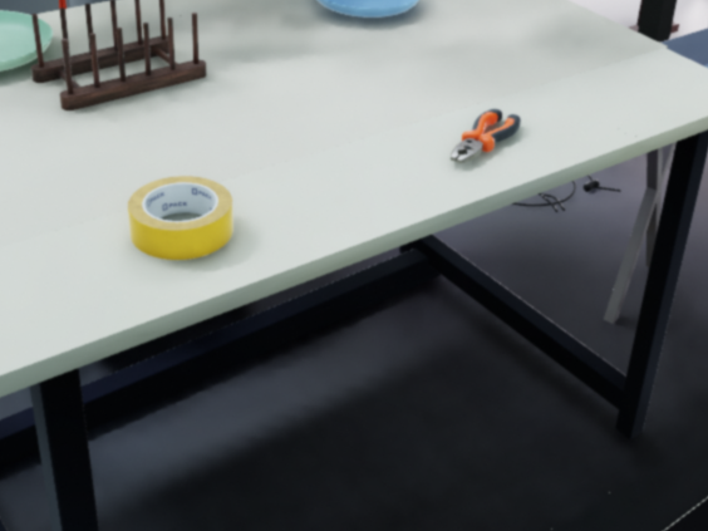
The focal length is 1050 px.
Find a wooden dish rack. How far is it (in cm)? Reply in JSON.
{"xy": [45, 73], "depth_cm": 147.1}
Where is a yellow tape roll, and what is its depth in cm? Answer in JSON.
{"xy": [178, 240], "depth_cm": 113.0}
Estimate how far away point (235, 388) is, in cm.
205.0
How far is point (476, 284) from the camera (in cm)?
225.6
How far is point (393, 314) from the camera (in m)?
2.287
